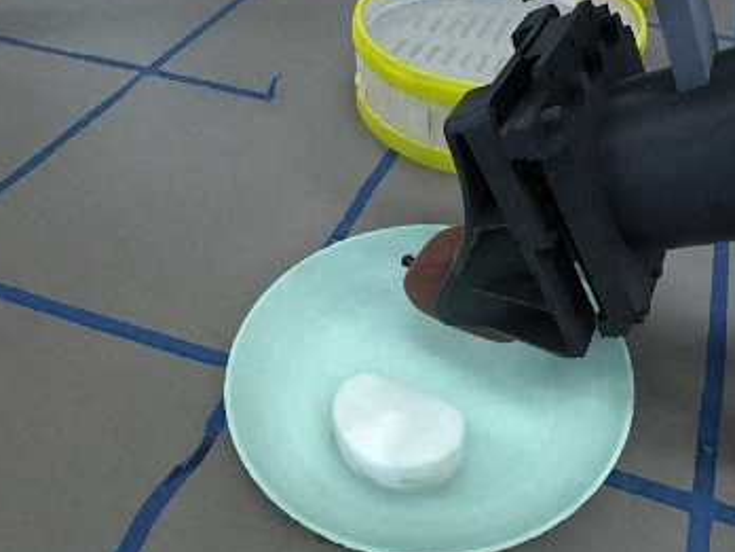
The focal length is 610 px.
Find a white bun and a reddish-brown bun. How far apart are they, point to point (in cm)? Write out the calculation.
White bun: at (389, 424), depth ≈ 26.7 cm
Reddish-brown bun: at (438, 259), depth ≈ 26.9 cm
Offset in the image plane ≈ 7.5 cm
Depth offset = 26.9 - 26.7 = 0.2 cm
Distance = sqrt(offset in the image plane^2 + depth offset^2) = sqrt(7.5^2 + 0.2^2) = 7.5 cm
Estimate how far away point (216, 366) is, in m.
0.334
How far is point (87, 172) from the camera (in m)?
0.438
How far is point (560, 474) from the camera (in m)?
0.283
